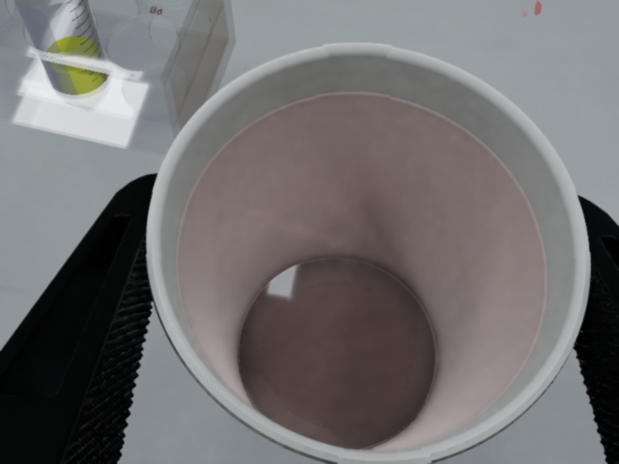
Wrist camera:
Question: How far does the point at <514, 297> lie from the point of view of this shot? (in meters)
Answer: 0.130m.

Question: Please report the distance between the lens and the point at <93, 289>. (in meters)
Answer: 0.106m.

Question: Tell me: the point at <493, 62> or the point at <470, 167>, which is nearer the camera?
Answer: The point at <470, 167>.

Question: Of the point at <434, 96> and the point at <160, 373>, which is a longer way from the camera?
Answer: The point at <160, 373>.

